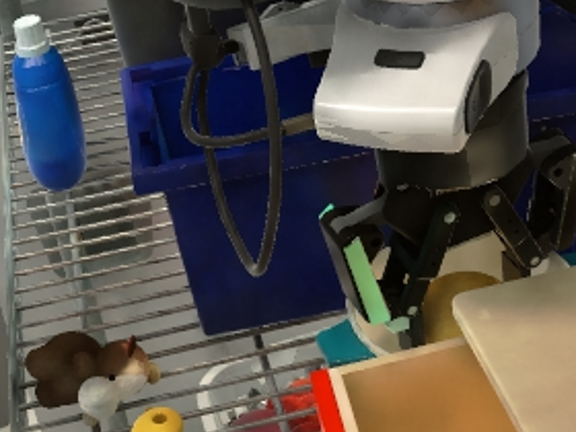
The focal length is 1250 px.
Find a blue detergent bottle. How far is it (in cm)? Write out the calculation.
Location: (54, 169)
Endpoints: (37, 57), (63, 191)
Size in pixels = sqrt((63 - 37)^2 + (191 - 57)^2) = 136 px
Actual size: about 10.2 cm
Depth = focal length * actual size / size in pixels = 1250 * 10.2 / 136 = 93.8 cm
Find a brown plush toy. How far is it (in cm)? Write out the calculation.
Location: (105, 379)
Endpoints: (64, 331), (115, 411)
Size in pixels = sqrt((115 - 64)^2 + (411 - 331)^2) = 95 px
Actual size: about 5.4 cm
Depth = focal length * actual size / size in pixels = 1250 * 5.4 / 95 = 71.1 cm
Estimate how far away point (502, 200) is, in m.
0.620
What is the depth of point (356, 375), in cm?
57.7
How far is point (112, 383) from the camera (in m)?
0.700
